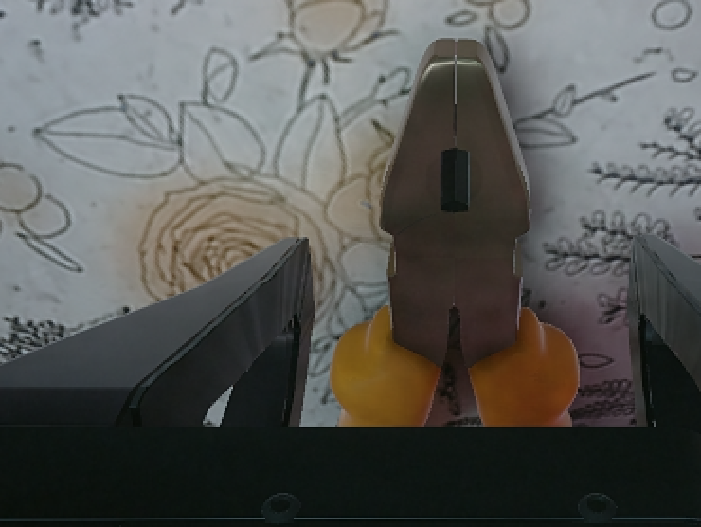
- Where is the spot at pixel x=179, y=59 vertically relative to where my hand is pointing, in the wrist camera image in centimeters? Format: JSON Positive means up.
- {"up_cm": 2.2}
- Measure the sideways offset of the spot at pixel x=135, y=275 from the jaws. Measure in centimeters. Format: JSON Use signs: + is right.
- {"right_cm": -6.5}
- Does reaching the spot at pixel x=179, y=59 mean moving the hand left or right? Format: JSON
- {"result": "left"}
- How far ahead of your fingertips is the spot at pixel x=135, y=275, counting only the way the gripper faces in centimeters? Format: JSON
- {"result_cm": 3.6}
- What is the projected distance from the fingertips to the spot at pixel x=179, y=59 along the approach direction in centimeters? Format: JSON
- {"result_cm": 3.6}
